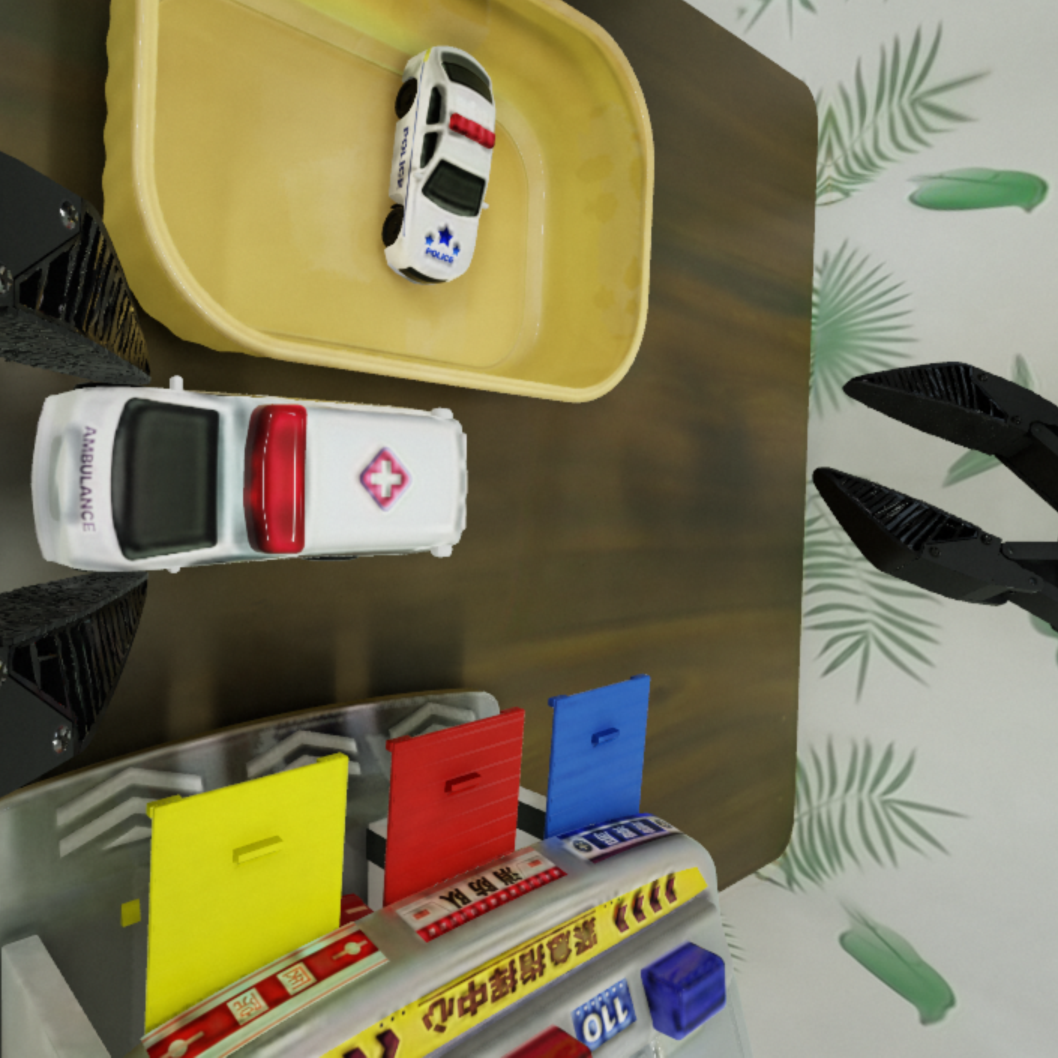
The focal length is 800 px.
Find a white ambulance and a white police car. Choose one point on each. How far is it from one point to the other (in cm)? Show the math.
White ambulance: at (362, 483), depth ≈ 19.8 cm
White police car: at (426, 200), depth ≈ 34.3 cm
Gap across the image ≈ 12.2 cm
Depth gap = 34.3 − 19.8 = 14.5 cm
Total distance = √(gap across the image² + depth gap²) = √(12.2² + 14.5²) = 18.9 cm
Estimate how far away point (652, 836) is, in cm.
29.4
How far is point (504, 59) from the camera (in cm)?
36.7
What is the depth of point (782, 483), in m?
0.605
